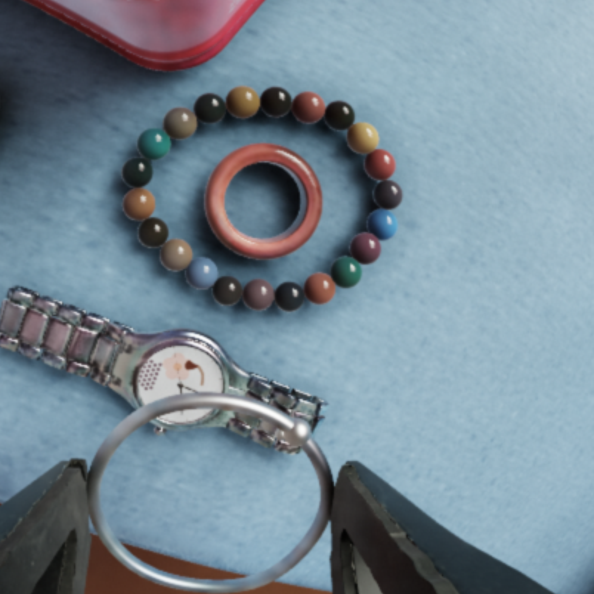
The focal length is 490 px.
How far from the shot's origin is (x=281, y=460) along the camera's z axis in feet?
0.48

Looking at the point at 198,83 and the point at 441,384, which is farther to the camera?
the point at 441,384

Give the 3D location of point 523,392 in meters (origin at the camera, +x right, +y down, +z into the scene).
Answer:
(0.079, 0.030, 0.157)

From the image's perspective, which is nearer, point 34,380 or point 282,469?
point 34,380

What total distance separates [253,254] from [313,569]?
118mm

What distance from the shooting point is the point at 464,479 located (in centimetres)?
16.2

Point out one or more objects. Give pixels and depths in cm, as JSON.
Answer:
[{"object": "thin bangle", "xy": [300, 432], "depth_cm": 8.6}, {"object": "reddish-brown ring", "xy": [290, 161], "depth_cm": 11.7}, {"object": "multicolour bead bracelet", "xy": [291, 296], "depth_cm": 12.5}]

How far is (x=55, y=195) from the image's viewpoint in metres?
0.12

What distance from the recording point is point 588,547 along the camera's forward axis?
19.0 cm

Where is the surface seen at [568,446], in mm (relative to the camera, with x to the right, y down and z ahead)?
(108, 53, 168)

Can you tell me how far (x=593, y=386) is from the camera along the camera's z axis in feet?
0.54

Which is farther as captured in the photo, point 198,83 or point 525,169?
point 525,169

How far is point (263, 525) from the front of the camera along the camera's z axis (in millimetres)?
153

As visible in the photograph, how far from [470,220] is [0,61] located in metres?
0.14

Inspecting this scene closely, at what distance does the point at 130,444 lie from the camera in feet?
0.45

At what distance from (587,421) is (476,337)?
69 mm

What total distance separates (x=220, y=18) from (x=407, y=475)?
14.4cm

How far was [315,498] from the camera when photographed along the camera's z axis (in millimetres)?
153
